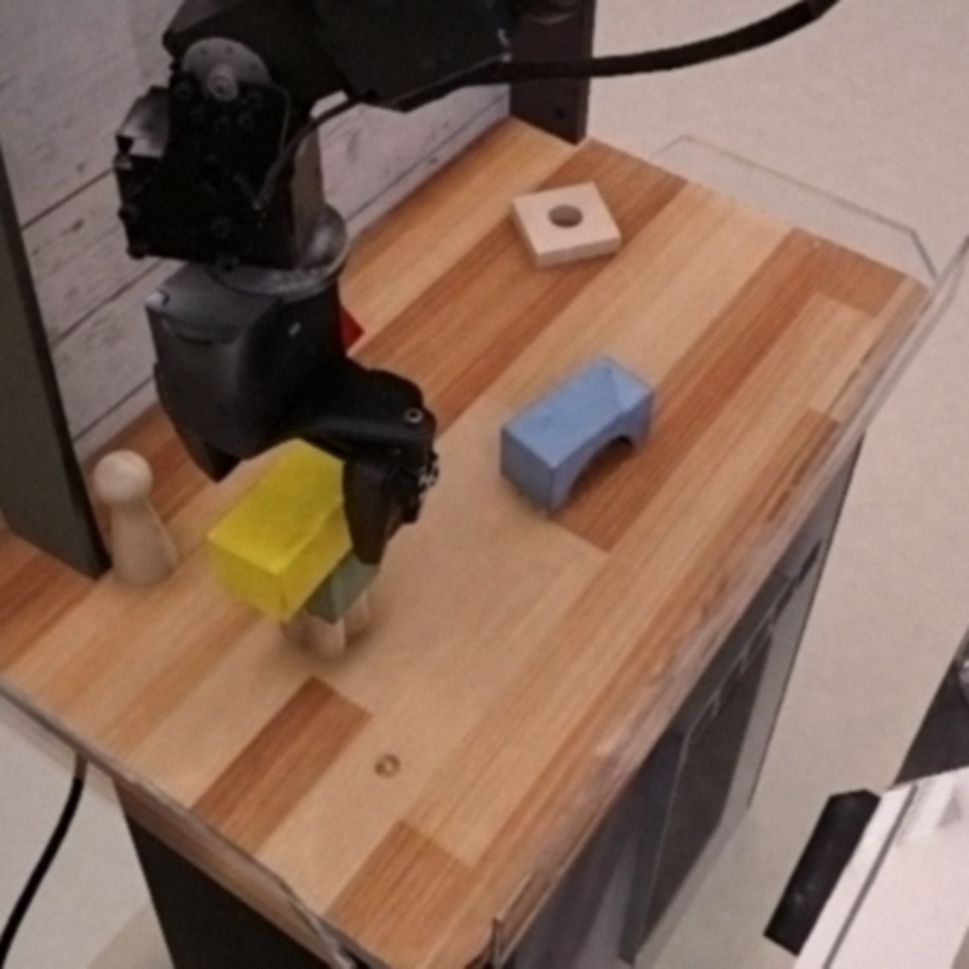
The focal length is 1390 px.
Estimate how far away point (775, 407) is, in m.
0.60
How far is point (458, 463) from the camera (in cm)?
57.2
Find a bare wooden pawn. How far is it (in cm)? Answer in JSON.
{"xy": [148, 552], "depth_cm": 51.2}
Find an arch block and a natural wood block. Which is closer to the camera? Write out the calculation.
Arch block: at (567, 431), depth ≈ 54.6 cm
Natural wood block: at (561, 204), depth ≈ 67.6 cm
Comparison: 54.6 < 67.6
Answer: arch block
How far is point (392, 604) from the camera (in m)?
0.52
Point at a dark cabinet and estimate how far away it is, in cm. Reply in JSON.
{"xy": [711, 751], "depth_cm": 68.2}
